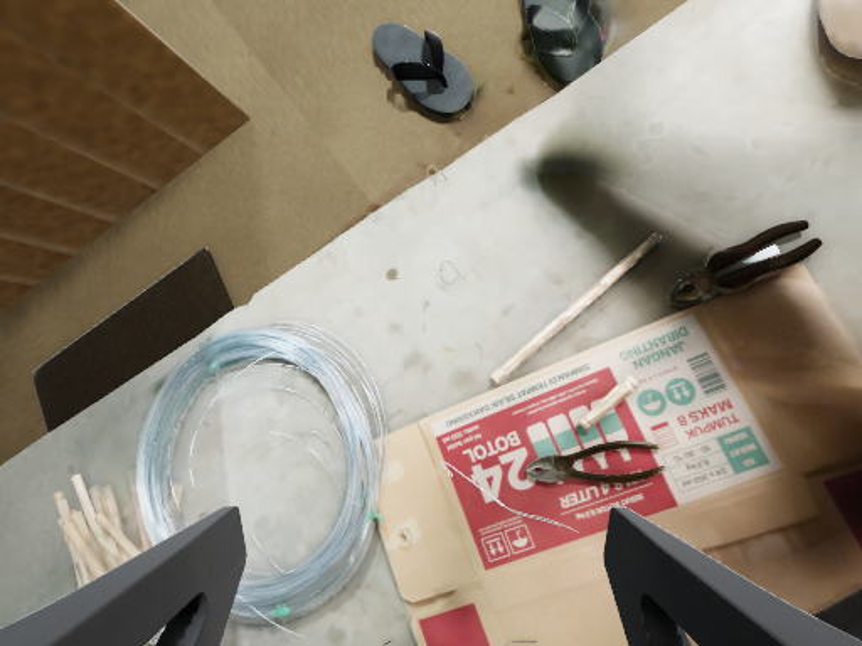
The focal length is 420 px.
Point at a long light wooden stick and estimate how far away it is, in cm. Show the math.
Pixel: (633, 256)
Edge pixels: (493, 380), (658, 235)
Size in the image = √((658 - 493)² + (380 - 235)²) = 220 px
Actual size ≈ 26.9 cm
Distance = focal length · actual size / size in the image = 420 · 26.9 / 220 = 51.4 cm
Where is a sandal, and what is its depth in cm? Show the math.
Pixel: (448, 76)
Edge pixels: (402, 86), (444, 49)
Size in the image = √((444 - 402)² + (86 - 49)²) = 56 px
Actual size ≈ 10.2 cm
Distance = focal length · actual size / size in the image = 420 · 10.2 / 56 = 76.5 cm
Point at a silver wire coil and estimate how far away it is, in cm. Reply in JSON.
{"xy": [354, 540], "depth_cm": 55.6}
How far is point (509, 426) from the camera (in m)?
0.530
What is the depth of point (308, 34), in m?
0.909
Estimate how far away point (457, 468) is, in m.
0.541
